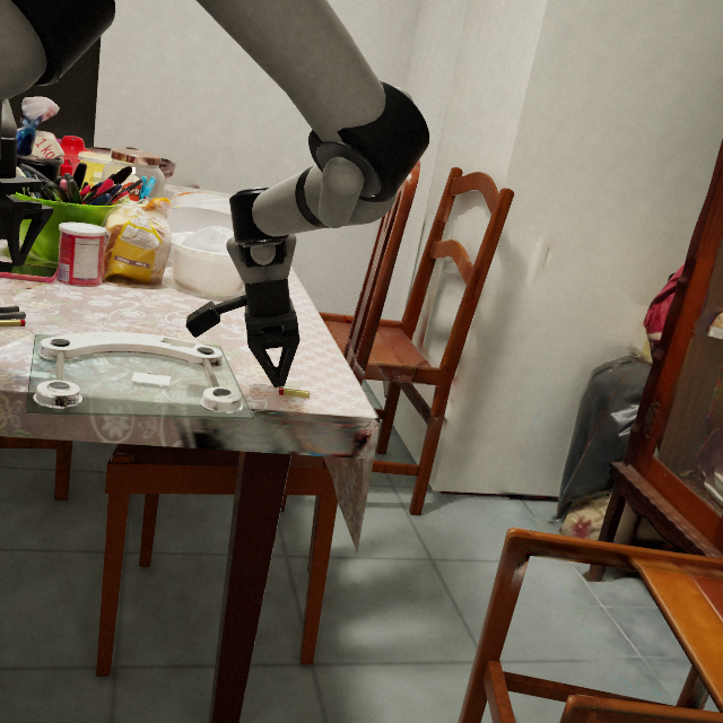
the food bag near (125, 225) distance from viewpoint	5 feet.
depth at the wooden chair near (687, 582)	5 feet.
depth of the point at (325, 566)	5 feet.
